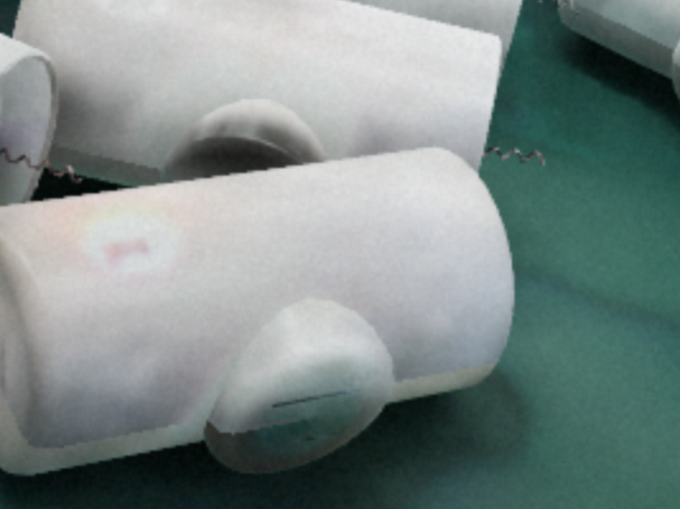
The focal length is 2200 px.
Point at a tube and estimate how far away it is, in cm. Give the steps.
Pixel: (375, 263)
Endpoints: (210, 178), (251, 472)
Span in pixels = sqrt((251 - 210)^2 + (472 - 178)^2) = 297 px
Physical span ≈ 5.1 cm
Distance = focal length * physical span / span in pixels = 2200 * 5.1 / 297 = 37.8 cm
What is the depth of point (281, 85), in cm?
41.7
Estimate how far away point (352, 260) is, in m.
0.375
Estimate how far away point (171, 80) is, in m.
0.416
